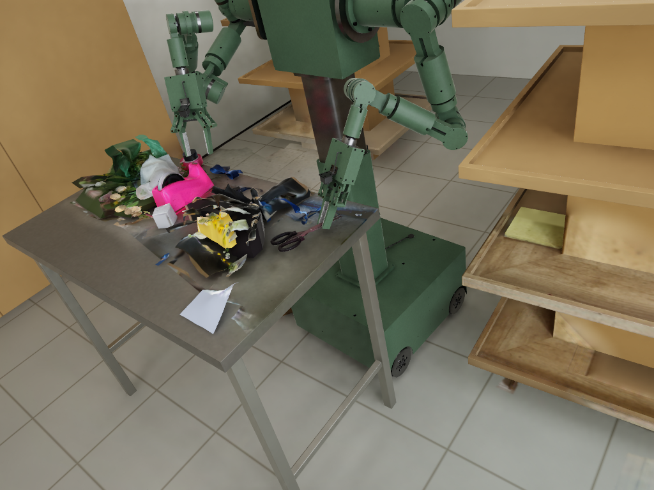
Camera-wise, the bouquet at pixel <220, 244> or the yellow green stationery at pixel <552, 230>, which is closer? Answer: bouquet
Measure the straight-line distance from the yellow green stationery at pixel <552, 230> to the pink tape dispenser at pixel <197, 175>. Give it in metres. Leave out the unit. Answer: 1.16
Camera-to-white block at pixel <165, 219> range? Give it in metres. Leave out the unit. Answer: 1.54
Can you tell me which is farther away, the pink tape dispenser at pixel <197, 175> or the white sheet at pixel <207, 307>? Answer: pink tape dispenser
Please report the distance between the lens and the scissors at pixel <292, 238>. Give it in metres. Leave out the unit. Answer: 1.32
If I'm looking through this camera, how far away is the spot at <359, 56>? Give it in metres. Leave out the unit. Answer: 1.48
